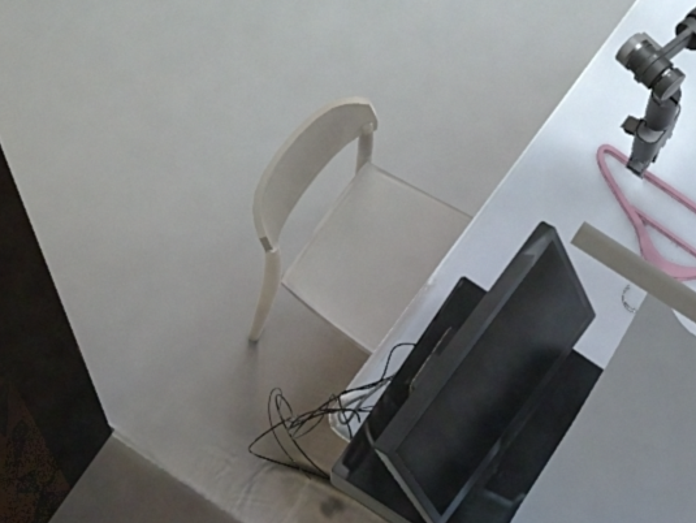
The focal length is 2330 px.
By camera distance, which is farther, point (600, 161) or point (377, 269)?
point (377, 269)

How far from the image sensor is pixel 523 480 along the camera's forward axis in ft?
12.47

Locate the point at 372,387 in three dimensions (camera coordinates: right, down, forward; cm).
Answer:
(4.1, 21.1, 392.8)

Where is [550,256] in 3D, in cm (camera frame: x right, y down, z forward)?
(31.0, -0.7, 359.8)

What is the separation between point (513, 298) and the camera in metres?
3.56

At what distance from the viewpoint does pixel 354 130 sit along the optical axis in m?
4.19

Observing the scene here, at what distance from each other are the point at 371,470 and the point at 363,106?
69.7 centimetres

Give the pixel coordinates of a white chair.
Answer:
(397, 232)

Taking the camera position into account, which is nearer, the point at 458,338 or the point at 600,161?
the point at 458,338

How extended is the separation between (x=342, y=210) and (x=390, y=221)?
9.3cm

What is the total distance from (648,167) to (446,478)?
0.67m

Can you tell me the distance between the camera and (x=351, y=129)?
4179 mm

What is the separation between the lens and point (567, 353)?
12.447 ft

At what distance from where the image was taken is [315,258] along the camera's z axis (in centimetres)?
434.4

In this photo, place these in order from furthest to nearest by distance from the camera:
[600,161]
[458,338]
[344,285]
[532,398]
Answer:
[344,285] → [600,161] → [532,398] → [458,338]

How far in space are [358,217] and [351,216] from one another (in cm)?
1.2

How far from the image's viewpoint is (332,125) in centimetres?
412.7

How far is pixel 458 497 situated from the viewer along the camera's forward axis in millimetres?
3718
